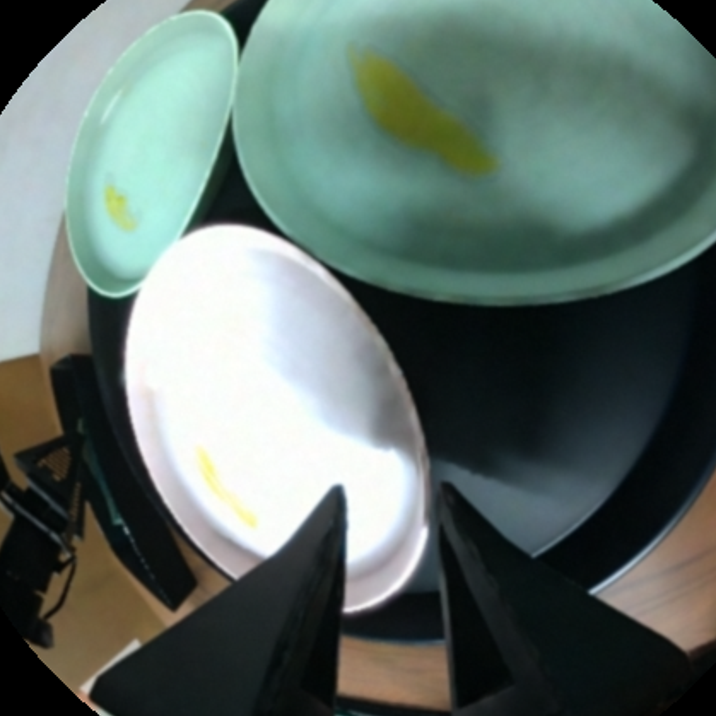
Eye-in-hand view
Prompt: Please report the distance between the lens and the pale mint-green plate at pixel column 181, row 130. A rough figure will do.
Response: 12 centimeters

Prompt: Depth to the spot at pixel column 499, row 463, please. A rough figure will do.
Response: 9 centimeters

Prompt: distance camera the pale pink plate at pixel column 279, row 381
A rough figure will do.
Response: 12 centimeters

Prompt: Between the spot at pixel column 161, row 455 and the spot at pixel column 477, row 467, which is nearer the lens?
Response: the spot at pixel column 477, row 467

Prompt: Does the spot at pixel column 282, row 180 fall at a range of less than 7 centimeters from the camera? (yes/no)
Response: no

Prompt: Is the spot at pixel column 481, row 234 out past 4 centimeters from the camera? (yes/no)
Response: yes

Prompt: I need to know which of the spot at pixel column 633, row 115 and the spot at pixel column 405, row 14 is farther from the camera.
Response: the spot at pixel column 405, row 14

